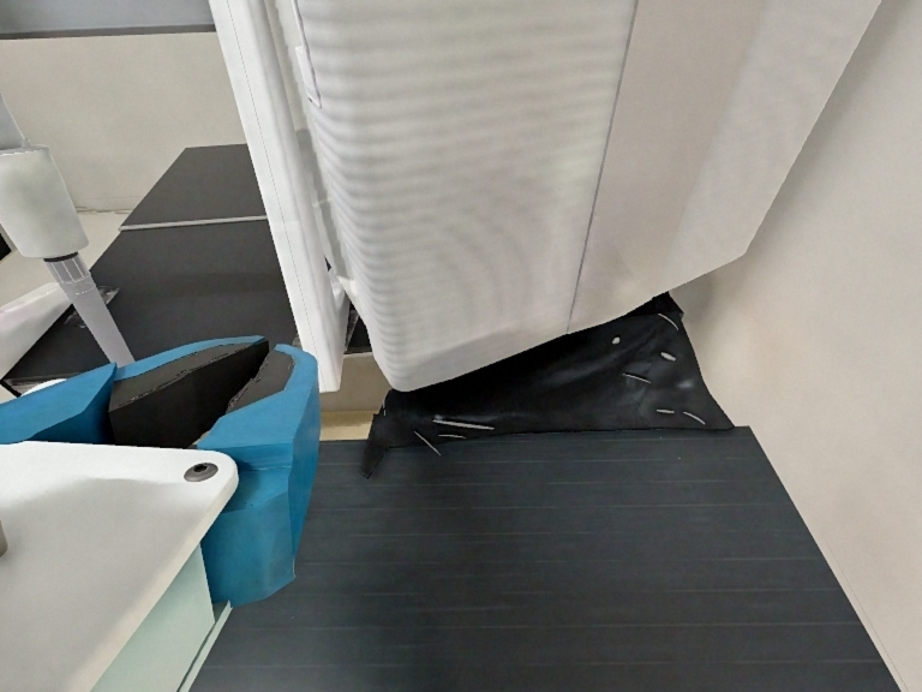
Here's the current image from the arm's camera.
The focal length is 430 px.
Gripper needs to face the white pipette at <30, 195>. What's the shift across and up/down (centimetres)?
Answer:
Go 15.5 centimeters to the left and 6.6 centimeters up.
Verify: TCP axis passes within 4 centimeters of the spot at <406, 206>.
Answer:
no
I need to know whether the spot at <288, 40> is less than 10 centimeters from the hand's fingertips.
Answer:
no
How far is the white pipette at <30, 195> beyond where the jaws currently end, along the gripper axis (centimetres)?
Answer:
Roughly 6.9 centimeters ahead of the tips.
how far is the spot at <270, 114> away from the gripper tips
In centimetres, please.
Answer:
Looks like 14.5 centimeters.
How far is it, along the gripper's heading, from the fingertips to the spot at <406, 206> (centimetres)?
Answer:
About 3.6 centimeters, forward only.
